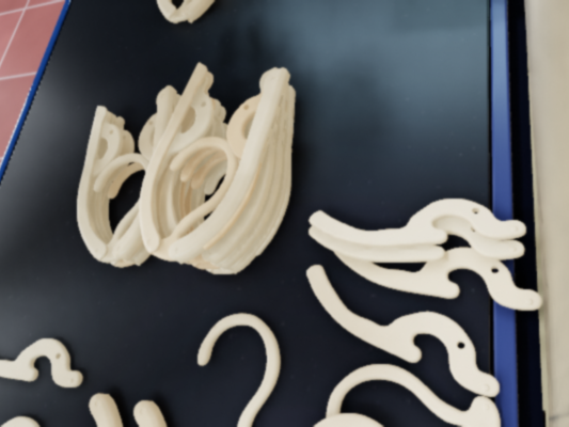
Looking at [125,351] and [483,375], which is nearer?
[483,375]

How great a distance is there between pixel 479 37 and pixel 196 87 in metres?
0.179

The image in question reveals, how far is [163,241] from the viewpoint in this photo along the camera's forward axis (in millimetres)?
277

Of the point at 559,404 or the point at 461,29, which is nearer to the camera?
the point at 559,404

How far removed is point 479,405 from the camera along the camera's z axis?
21.5cm

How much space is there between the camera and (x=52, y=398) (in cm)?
31.1

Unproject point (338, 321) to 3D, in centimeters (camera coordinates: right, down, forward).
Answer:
(2.9, 5.7, 25.6)

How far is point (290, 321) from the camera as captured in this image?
271 mm

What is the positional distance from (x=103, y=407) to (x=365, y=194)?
19.4 cm

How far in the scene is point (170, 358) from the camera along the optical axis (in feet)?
0.954

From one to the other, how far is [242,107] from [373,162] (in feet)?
0.280

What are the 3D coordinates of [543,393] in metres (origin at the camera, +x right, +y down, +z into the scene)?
(0.122, 0.085, 0.225)

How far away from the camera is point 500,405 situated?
218 millimetres

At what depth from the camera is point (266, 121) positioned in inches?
11.07

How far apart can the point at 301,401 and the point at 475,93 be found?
0.200 meters

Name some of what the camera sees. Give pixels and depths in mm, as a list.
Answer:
- cream hooked bar [486, 223]: 241 mm

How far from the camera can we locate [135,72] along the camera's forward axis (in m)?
0.410

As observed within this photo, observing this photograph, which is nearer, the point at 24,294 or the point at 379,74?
the point at 379,74
